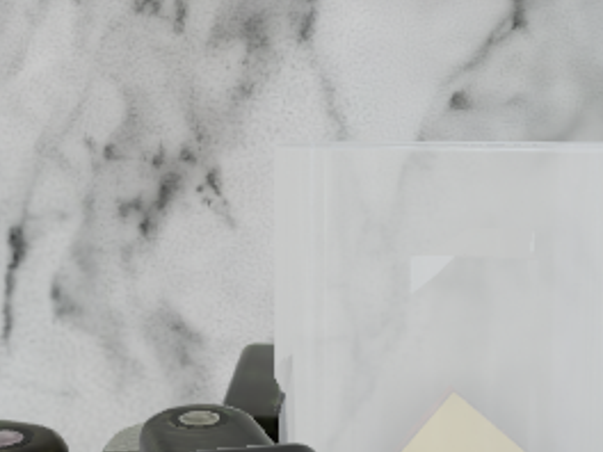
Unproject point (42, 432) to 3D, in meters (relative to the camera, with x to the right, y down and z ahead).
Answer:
(-0.025, 0.020, 0.116)

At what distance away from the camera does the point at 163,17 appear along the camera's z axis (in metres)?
0.303

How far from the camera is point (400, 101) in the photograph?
30.3 cm

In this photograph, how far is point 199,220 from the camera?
31.0 centimetres

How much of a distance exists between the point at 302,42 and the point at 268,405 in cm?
18.2

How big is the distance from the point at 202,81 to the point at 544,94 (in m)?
0.088

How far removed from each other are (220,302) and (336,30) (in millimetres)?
77

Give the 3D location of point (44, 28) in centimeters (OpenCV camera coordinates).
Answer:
(-6.6, -5.1, 30.5)

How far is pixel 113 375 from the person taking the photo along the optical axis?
0.317 meters

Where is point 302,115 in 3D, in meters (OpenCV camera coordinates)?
(0.000, -0.028, 0.305)

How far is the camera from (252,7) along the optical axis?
302 millimetres

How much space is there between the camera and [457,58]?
30.1 cm

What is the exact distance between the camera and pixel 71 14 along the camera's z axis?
0.304m

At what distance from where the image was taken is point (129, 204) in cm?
31.0

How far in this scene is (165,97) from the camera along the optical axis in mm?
306
